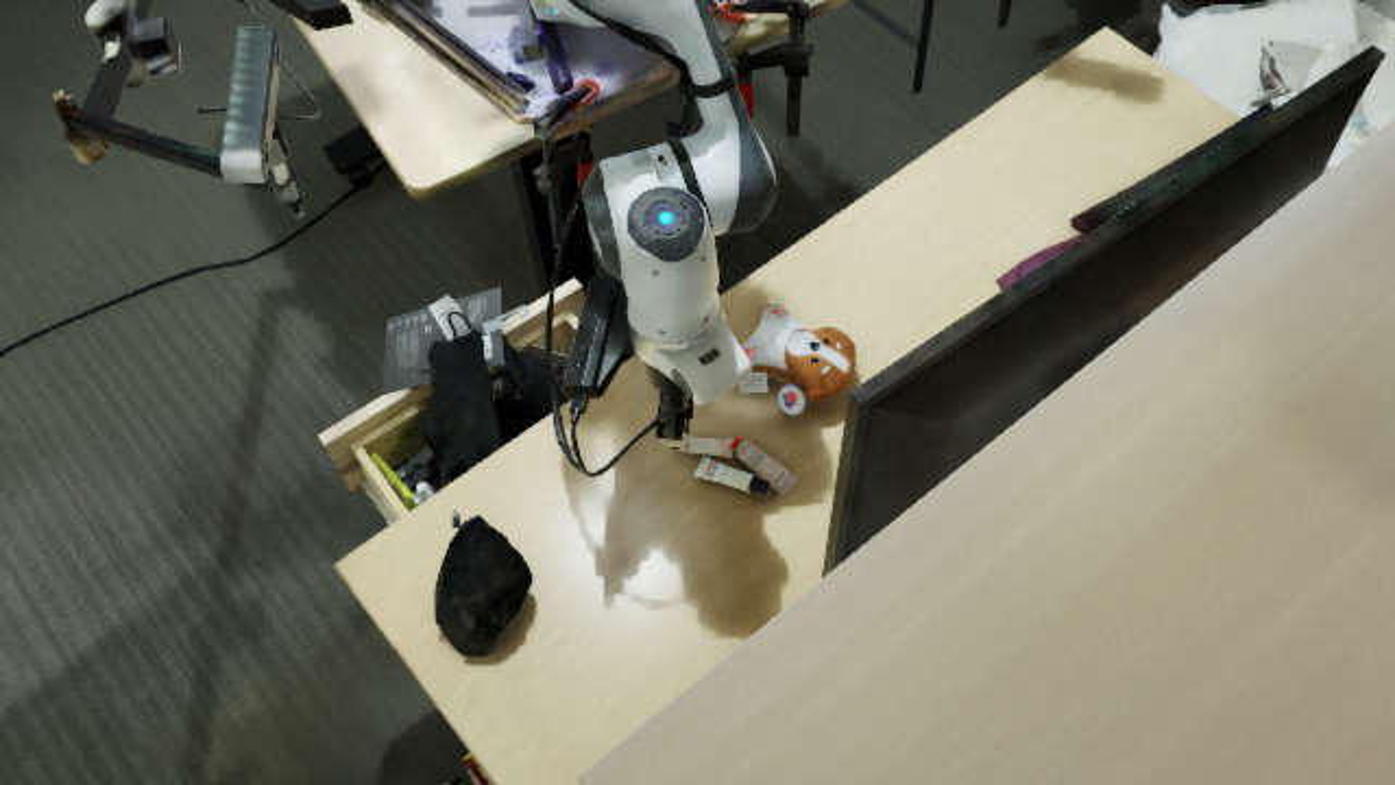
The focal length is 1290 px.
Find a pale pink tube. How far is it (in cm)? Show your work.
Pixel: (766, 467)
Opposite edges: (741, 443), (791, 488)
Span in the image = √((791 − 741)² + (488 − 443)²) = 67 px
Real span ≈ 7.3 cm
Depth = focal length × real span / span in the image = 1290 × 7.3 / 67 = 140.6 cm
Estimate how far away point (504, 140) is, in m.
1.604
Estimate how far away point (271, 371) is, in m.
2.416
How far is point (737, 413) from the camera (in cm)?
144.6
